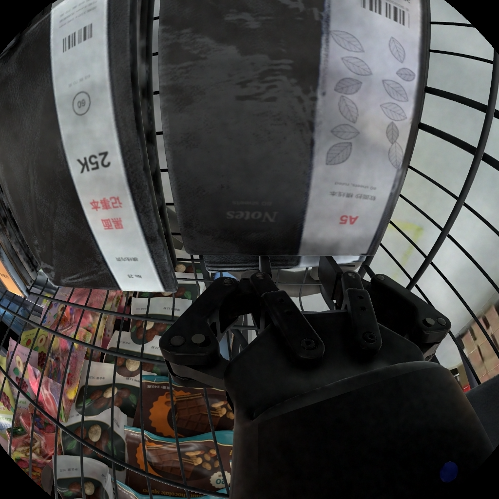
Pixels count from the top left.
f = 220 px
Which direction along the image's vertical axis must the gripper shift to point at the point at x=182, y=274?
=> Down.
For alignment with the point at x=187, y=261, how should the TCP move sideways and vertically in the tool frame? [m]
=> Left by 0.176 m; down by 0.134 m.
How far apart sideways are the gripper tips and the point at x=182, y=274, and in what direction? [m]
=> Left by 0.181 m.
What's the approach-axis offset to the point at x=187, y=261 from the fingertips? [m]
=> Roughly 0.266 m.
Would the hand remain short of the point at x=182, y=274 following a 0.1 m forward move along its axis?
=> Yes.
